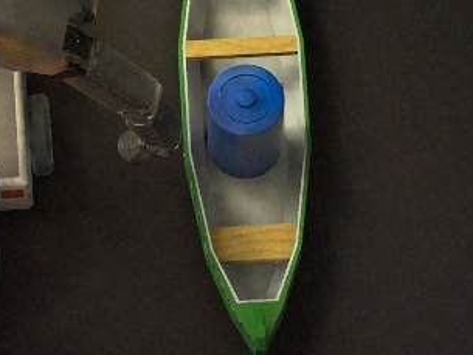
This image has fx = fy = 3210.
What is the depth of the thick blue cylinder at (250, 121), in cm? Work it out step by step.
Real size ~ 3.2 cm
Edges: (208, 121), (283, 121)
Size in the image = 283 - 208 = 75 px
Depth = focal length * real size / size in the image = 3210 * 3.2 / 75 = 137.0 cm
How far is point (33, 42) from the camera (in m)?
1.256
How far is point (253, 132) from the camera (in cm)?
137.8
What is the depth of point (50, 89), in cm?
145.1
